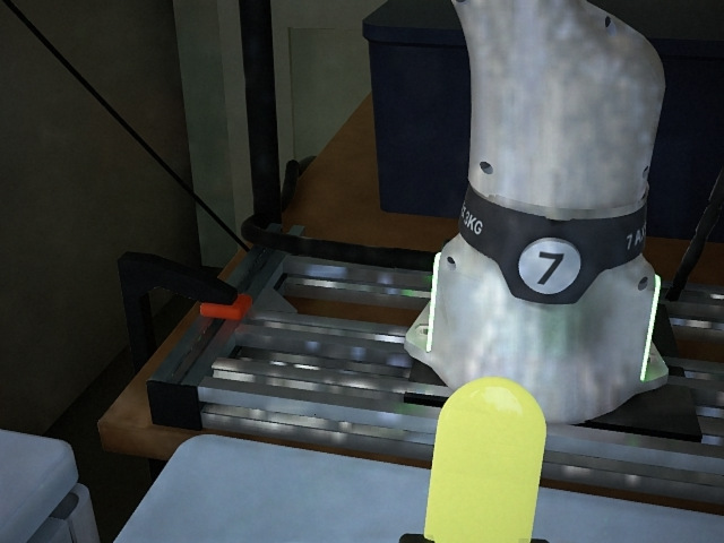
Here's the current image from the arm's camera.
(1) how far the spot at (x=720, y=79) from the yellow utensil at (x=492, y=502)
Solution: 686mm
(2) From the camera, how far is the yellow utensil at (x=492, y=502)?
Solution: 153mm
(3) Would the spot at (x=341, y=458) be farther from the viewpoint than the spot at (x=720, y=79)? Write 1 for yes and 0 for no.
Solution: 0
